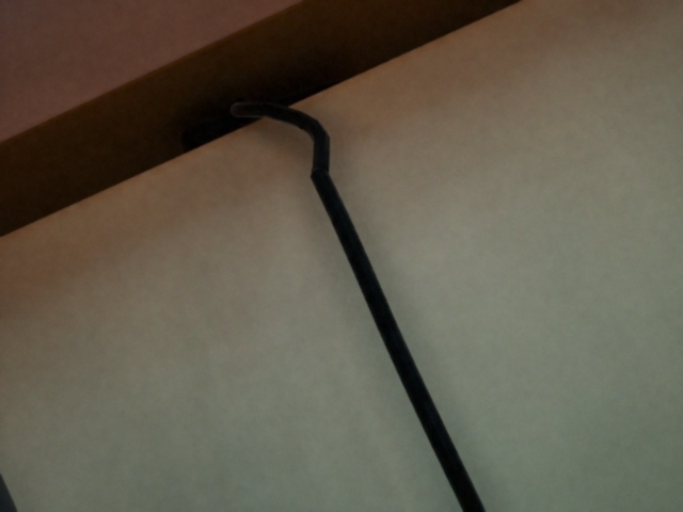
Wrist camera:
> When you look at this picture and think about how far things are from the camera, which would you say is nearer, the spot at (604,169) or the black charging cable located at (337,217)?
The black charging cable located at (337,217)
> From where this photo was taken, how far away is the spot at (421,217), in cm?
18.3 cm
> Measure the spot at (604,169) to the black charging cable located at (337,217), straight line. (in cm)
7.6 cm
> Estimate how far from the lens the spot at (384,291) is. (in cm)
17.9 cm
